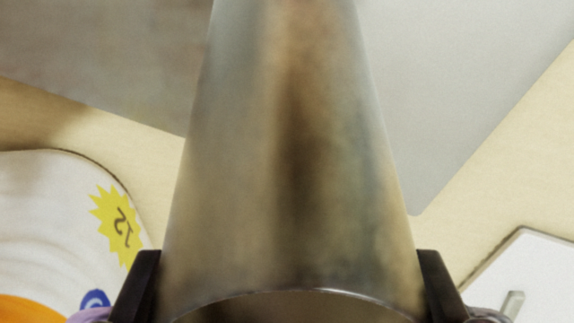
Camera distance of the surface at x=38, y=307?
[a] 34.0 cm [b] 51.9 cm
a
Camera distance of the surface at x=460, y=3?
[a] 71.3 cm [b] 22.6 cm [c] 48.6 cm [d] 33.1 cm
d
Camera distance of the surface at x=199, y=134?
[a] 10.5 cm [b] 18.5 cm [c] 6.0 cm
b
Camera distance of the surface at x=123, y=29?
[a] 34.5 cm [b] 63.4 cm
a
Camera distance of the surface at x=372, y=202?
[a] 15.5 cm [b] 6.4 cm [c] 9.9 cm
a
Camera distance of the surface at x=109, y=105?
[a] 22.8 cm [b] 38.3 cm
b
